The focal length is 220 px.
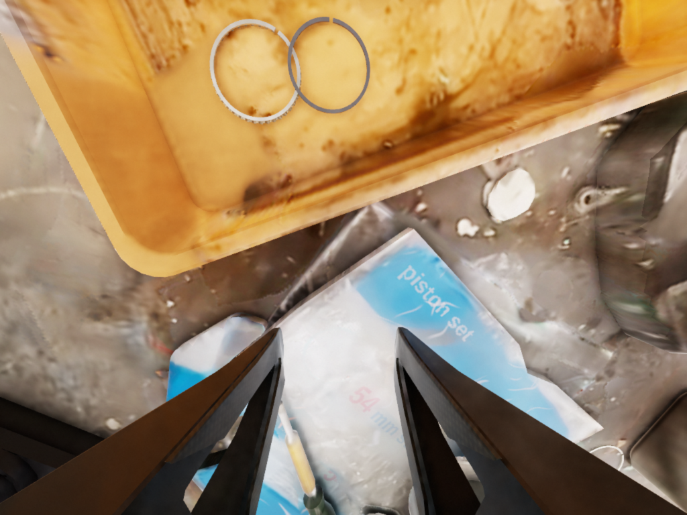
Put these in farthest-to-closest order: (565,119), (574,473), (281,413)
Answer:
(281,413), (565,119), (574,473)

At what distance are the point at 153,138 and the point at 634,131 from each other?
33.0 cm

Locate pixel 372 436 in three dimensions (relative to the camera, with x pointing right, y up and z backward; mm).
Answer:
(26, -163, -204)

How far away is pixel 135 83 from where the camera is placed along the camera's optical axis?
0.134m

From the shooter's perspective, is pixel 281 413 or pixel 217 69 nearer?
pixel 217 69

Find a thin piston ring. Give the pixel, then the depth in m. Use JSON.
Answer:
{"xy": [228, 29], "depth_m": 0.134}

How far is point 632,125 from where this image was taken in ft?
0.546

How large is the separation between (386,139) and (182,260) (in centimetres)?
15.0

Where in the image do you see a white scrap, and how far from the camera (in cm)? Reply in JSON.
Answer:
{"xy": [518, 196], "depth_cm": 16.8}

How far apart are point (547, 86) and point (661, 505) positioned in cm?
22.1

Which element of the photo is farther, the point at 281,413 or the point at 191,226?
the point at 281,413

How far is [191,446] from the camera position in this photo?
0.040 metres

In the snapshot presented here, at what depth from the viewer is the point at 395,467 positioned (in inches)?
8.43

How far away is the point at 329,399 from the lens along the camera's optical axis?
0.192 m

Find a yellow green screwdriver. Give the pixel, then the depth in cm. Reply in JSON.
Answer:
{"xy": [304, 473], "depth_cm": 18.6}

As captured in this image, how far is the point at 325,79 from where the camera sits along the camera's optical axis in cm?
14.6

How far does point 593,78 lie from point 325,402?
306mm

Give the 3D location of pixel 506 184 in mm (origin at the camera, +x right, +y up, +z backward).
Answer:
(121, 54, -165)

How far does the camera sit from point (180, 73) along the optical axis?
0.140m

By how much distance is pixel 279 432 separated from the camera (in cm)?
19.6
